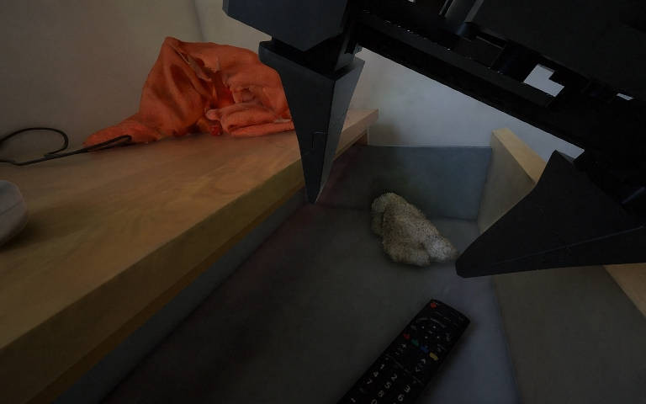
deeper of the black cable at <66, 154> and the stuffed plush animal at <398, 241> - the stuffed plush animal
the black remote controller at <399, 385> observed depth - 24.2 cm
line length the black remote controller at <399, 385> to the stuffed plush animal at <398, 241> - 22.1 cm
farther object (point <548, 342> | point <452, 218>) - point <452, 218>
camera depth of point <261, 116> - 38.7 cm
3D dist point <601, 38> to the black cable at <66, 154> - 43.7 cm
